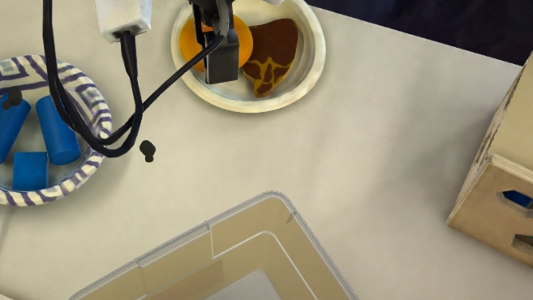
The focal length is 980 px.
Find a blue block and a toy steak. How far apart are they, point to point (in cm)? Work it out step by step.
Blue block: at (35, 168), depth ~ 88.8 cm
Toy steak: at (265, 79), depth ~ 94.9 cm
Gap in the image plane ~ 22.6 cm
Depth gap = 94.9 - 88.8 = 6.1 cm
Total distance = sqrt(gap in the image plane**2 + depth gap**2) = sqrt(22.6**2 + 6.1**2) = 23.4 cm
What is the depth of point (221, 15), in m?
0.778
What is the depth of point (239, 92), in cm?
95.5
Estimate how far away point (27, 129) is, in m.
0.927
